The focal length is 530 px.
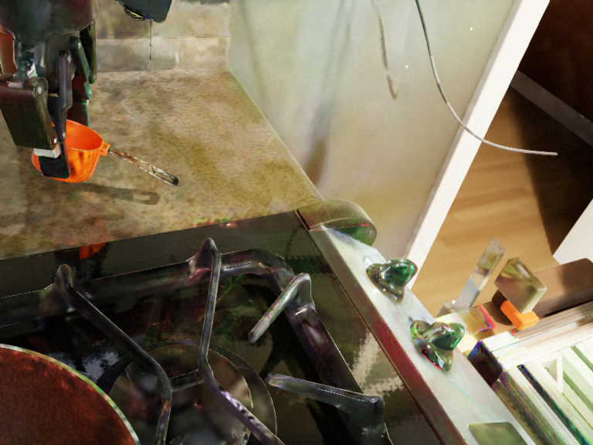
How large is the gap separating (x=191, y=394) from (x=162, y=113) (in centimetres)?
37.9

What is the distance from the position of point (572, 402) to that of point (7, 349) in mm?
516

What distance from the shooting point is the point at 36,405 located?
263 millimetres

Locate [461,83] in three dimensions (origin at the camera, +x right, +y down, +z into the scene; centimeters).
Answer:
(30.0, -25.4, 97.1)

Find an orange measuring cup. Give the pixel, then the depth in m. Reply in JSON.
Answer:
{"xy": [89, 154], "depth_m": 0.446}

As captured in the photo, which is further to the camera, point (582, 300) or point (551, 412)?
point (582, 300)

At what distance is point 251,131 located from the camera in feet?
2.037

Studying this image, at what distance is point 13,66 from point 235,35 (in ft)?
0.920

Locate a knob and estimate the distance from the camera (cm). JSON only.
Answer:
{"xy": [445, 339], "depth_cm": 44.2}

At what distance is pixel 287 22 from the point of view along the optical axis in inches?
29.02

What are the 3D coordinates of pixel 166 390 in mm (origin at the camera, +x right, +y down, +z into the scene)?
(-74, 95, 303)

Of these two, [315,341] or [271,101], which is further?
[271,101]

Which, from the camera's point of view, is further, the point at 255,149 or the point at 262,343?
the point at 255,149

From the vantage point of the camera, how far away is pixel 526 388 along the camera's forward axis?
19.60 inches

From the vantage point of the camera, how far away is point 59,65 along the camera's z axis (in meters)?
0.390

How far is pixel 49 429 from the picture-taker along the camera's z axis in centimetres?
26.1

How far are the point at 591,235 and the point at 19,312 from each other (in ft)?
6.343

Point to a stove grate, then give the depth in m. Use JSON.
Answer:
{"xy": [324, 357], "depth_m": 0.372}

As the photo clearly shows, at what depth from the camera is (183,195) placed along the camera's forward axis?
51.6 centimetres

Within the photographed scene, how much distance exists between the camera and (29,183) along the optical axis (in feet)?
1.613
